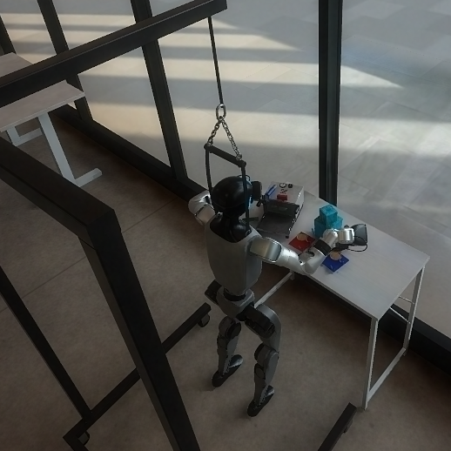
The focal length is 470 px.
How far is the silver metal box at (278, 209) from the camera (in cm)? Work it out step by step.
Actual span ≈ 24.9 cm
Edges: (273, 233), (284, 182)
Span in pixels = √((284 - 273)² + (233 - 182)²) = 52 px
Distance from the camera = focal length × actual span / span in pixels = 470 × 24.9 / 52 = 225.1 cm
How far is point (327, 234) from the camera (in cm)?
174.3
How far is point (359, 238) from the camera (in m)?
1.793
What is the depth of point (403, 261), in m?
1.953
